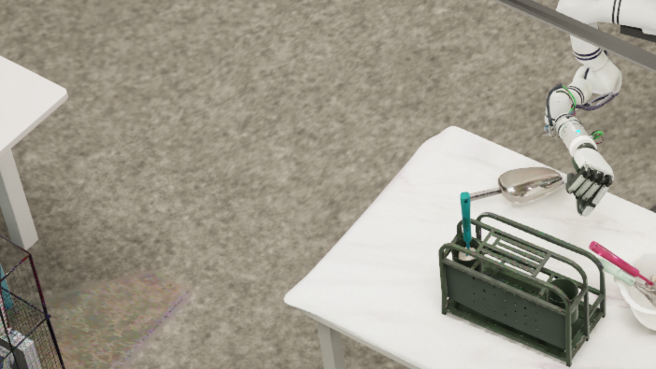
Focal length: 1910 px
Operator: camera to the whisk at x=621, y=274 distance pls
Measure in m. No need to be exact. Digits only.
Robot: 4.4
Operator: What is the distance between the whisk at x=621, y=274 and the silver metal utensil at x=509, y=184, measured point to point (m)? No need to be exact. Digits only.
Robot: 0.5
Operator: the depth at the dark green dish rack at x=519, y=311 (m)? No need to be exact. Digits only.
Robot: 4.4
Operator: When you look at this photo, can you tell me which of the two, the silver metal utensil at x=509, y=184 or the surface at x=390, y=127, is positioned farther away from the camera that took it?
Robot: surface at x=390, y=127
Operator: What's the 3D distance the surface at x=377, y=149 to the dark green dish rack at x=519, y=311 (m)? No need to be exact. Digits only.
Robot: 1.7
